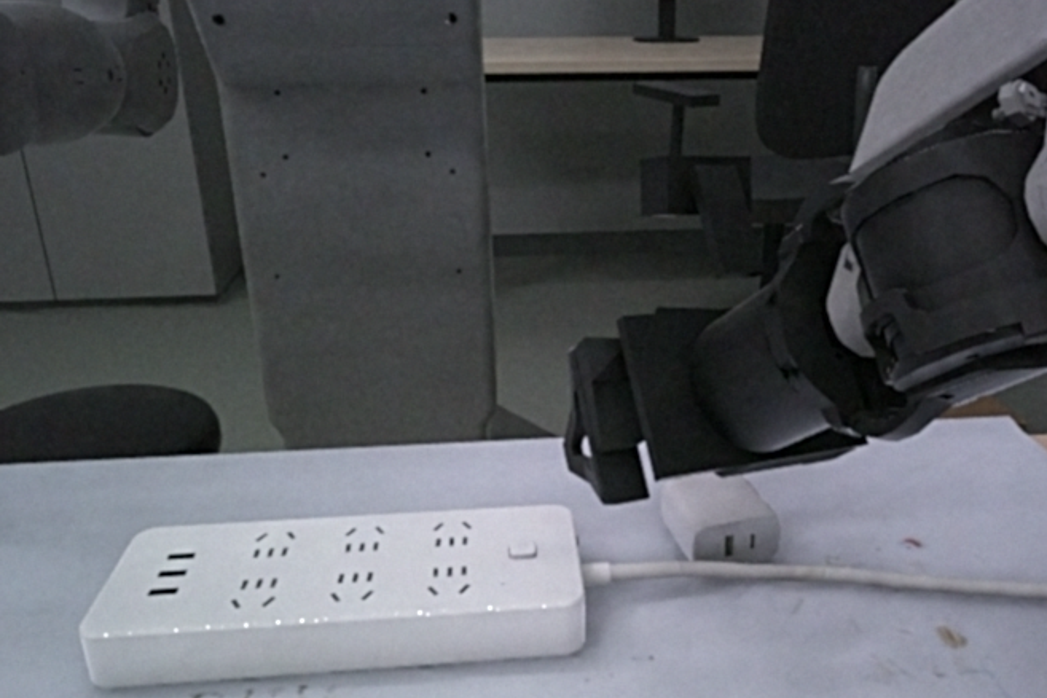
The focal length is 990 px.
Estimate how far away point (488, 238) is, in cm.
75.8
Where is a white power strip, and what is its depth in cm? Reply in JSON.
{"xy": [145, 625], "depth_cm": 41.2}
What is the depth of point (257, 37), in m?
0.655
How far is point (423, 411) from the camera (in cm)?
80.1
